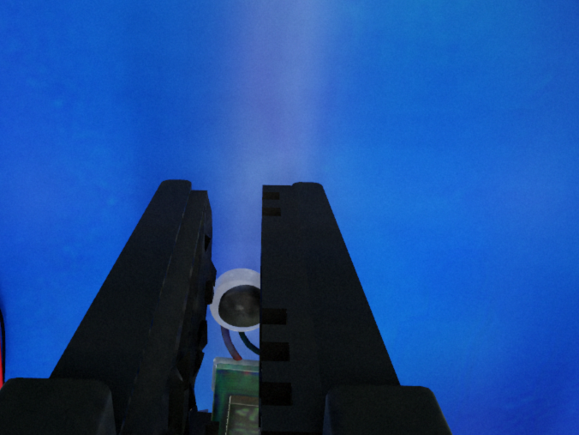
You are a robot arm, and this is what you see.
depth check: the surface at (x=254, y=223) vs the surface at (x=516, y=434), which is farther the surface at (x=516, y=434)
The surface at (x=516, y=434) and the surface at (x=522, y=228): distance? (in cm) Roughly is fine. roughly 6 centimeters
Are the camera and the surface at (x=106, y=395) separated by more than 7 centimeters? Return a boolean. false
What is the depth value of the surface at (x=510, y=204)? (in cm) Roughly is fine. roughly 11 centimeters
how far away is the surface at (x=439, y=317) from the camera in this shot
(in cm) Roughly is fine. roughly 12 centimeters
